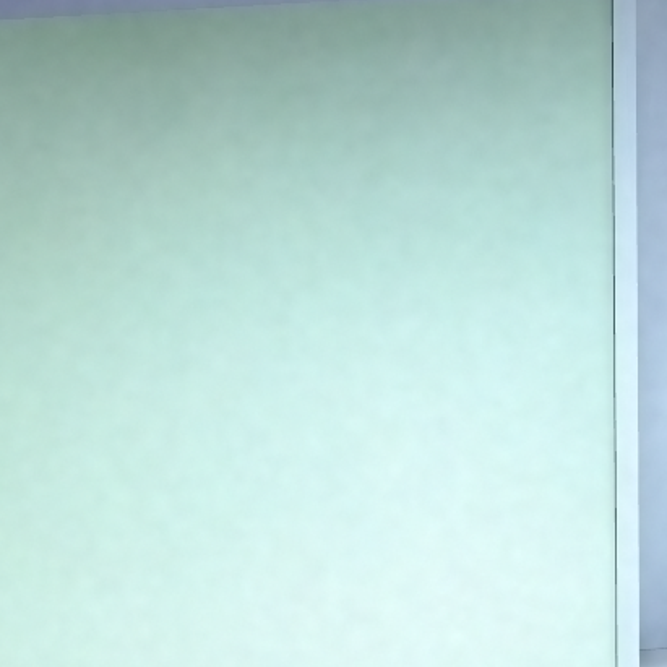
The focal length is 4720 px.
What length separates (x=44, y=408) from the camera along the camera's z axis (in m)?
2.90

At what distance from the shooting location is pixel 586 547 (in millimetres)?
2980

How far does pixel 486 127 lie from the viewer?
2.90m

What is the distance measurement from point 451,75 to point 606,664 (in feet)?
1.31

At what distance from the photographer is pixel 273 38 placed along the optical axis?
9.390 ft

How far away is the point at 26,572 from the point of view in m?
2.93

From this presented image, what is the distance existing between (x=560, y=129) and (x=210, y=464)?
0.985 feet

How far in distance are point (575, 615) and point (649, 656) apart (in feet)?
0.23

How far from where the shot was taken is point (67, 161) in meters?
2.86

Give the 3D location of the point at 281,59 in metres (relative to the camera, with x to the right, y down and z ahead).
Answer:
(-0.031, -0.166, 2.866)

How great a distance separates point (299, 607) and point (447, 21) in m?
0.38

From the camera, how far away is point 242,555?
2.95 metres

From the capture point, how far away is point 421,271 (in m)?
2.92

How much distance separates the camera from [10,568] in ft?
9.61

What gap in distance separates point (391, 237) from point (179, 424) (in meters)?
0.17

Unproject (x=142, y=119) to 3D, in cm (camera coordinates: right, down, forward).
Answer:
(-11.5, -12.9, 286.4)

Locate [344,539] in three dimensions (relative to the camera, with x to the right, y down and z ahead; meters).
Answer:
(0.007, 0.129, 2.955)
